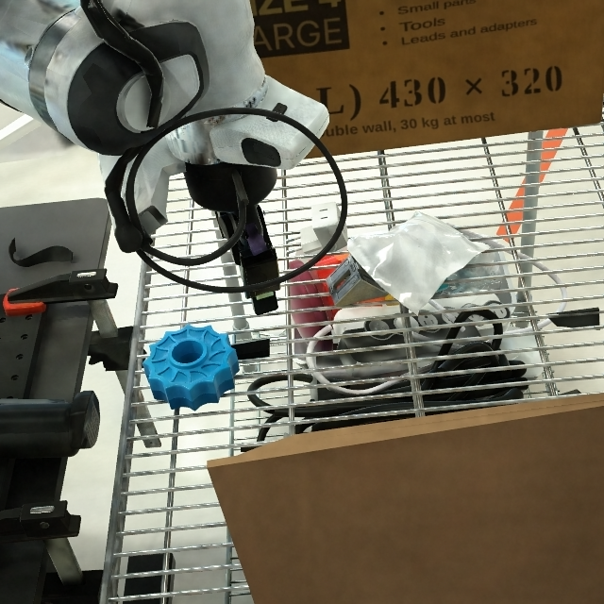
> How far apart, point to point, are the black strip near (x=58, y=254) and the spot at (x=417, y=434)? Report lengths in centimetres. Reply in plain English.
That's roughly 77.1 cm.
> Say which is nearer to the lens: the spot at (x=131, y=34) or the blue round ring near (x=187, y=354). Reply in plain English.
the spot at (x=131, y=34)
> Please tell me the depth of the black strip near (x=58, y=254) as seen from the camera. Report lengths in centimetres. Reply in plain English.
Estimated at 105.6 cm.
